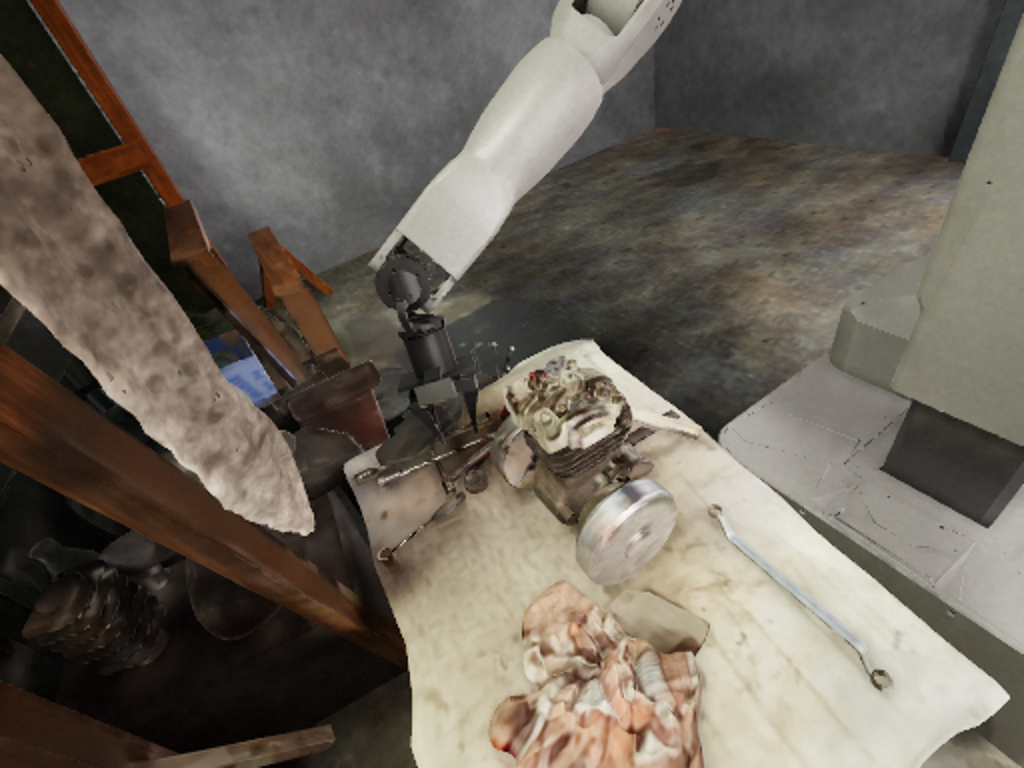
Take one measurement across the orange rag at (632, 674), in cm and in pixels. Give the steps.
True size ≈ 16.8 cm
Edge pixels: (526, 674), (698, 674)
Size in pixels = 698 − 526 = 172 px
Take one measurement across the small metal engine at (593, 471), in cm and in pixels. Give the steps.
True size ≈ 25.0 cm
Edge pixels: (517, 382), (659, 548)
Size in pixels = √((659 − 517)² + (548 − 382)²) = 218 px
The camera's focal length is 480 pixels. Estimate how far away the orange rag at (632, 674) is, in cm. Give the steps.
Depth = focal length × true size ÷ size in pixels = 480 × 16.8 ÷ 172 = 46.9 cm
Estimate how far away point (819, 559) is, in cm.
52.9
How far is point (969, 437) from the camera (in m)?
0.545
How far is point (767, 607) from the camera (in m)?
0.503
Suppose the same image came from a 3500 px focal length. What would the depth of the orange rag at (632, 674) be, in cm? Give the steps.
Depth = focal length × true size ÷ size in pixels = 3500 × 16.8 ÷ 172 = 341.9 cm
